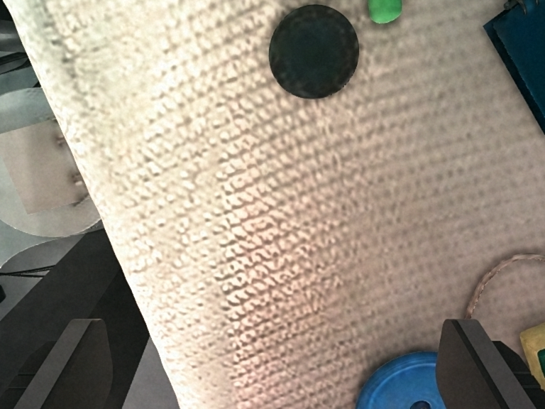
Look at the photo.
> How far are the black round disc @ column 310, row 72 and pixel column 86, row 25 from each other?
~0.146 metres
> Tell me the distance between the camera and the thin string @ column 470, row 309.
~0.359 metres
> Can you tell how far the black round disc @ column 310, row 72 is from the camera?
~0.304 metres
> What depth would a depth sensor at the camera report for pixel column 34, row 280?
~1.158 metres
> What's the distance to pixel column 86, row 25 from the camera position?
~0.294 metres
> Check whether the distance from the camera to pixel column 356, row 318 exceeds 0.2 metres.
yes
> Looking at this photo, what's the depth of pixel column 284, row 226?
~0.340 metres
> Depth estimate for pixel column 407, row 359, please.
~0.366 metres
